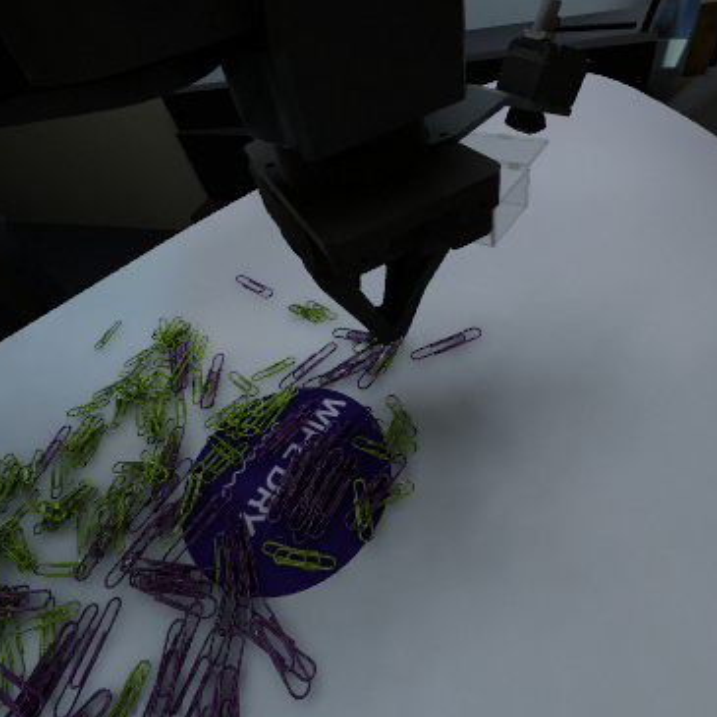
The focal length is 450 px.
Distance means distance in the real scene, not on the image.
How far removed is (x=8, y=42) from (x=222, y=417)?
0.720 ft

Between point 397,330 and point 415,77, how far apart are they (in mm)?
128

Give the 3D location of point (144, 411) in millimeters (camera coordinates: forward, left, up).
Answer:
(311, 148, -36)

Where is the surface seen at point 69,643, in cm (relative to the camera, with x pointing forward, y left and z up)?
(22.0, 13.8, -13.6)

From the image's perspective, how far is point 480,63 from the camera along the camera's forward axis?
113.6 cm

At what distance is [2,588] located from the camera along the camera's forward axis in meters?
0.242

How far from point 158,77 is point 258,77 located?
2.7cm

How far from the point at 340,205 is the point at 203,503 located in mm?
191

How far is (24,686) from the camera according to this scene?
0.689 feet

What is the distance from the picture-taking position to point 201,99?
152.5 centimetres

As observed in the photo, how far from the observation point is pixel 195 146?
1659 mm

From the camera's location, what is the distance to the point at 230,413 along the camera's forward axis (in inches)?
11.55

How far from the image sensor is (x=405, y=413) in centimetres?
26.1

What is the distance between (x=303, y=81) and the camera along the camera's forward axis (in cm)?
11.3

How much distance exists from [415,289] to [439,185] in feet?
0.240

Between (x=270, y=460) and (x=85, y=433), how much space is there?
0.139 m

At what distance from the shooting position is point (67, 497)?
0.272 meters

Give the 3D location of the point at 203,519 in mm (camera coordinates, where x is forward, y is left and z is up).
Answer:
(251, 86, -89)
